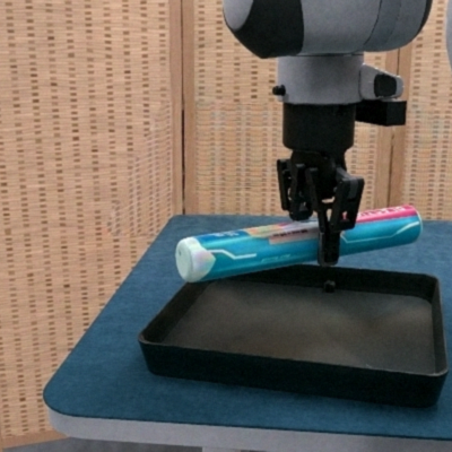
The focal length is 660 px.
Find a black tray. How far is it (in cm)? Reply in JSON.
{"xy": [376, 344], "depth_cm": 72.7}
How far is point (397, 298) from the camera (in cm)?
83.6
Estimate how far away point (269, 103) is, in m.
1.566
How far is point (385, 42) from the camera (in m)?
0.569
